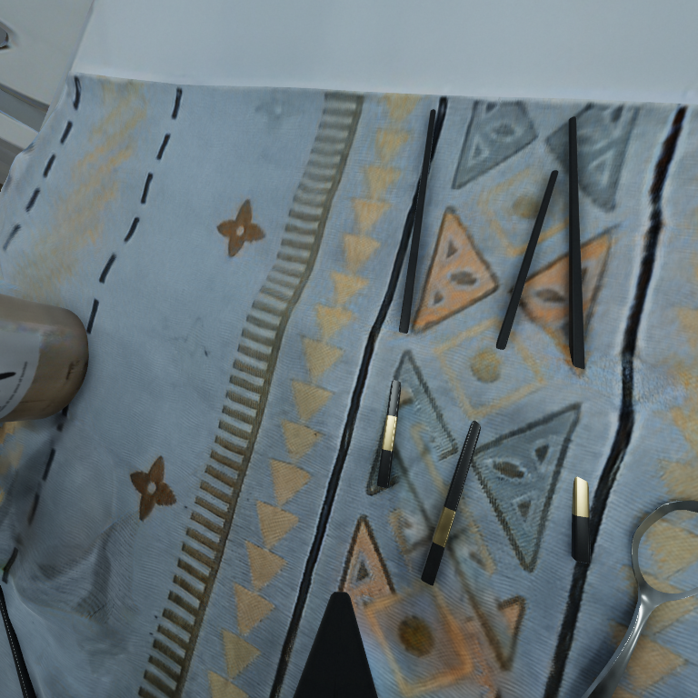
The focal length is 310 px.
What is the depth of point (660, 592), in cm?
14.2
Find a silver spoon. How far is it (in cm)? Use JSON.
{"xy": [627, 647], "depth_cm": 13.8}
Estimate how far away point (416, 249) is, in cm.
19.2
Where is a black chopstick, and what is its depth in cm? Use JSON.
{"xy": [460, 476], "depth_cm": 16.7}
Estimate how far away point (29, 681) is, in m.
0.22
